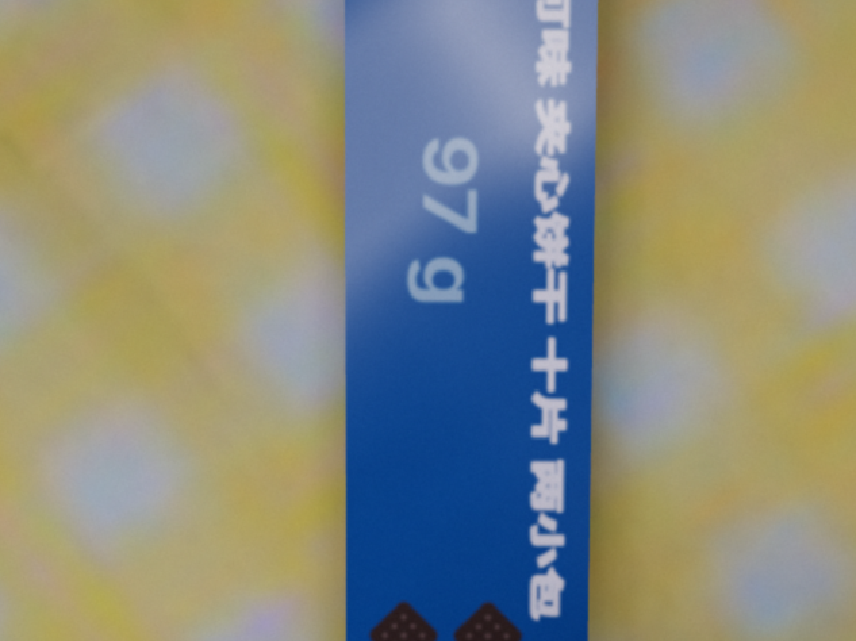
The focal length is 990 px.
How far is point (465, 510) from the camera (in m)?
0.187
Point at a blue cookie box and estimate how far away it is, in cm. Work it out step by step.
Pixel: (515, 360)
Edges: (346, 375), (591, 375)
Apparent size = 591 - 346 = 245 px
Physical size ≈ 4.6 cm
Distance = focal length * physical size / apparent size = 990 * 4.6 / 245 = 18.6 cm
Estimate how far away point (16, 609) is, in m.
0.237
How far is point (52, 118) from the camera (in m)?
0.228
